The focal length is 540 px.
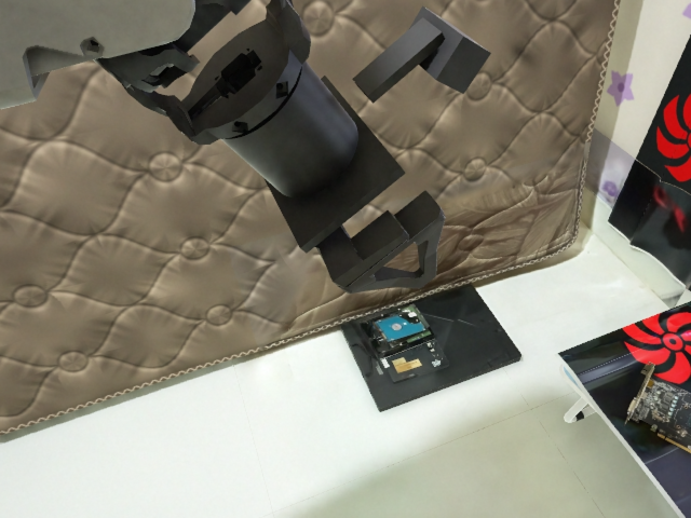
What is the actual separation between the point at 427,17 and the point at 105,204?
0.827 m

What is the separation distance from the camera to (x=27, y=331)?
1.072 meters

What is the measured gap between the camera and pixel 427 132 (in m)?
1.115

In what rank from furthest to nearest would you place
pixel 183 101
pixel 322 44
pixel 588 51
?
1. pixel 588 51
2. pixel 322 44
3. pixel 183 101

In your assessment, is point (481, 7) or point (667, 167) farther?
point (667, 167)

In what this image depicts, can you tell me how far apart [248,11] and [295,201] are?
2.259ft

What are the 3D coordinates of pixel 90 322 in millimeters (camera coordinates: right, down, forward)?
(-525, 130, 1109)

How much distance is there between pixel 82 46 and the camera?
182mm

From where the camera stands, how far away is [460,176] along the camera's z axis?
1215 millimetres

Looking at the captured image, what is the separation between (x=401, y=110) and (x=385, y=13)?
0.608 feet

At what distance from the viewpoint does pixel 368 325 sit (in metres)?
1.331

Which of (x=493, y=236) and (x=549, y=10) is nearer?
(x=549, y=10)

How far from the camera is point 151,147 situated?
93.6 centimetres

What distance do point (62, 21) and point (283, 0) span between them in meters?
0.102

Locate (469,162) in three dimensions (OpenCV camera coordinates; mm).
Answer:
(274, -214, 1198)

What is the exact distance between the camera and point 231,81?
266mm

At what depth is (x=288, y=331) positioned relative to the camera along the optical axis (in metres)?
1.319
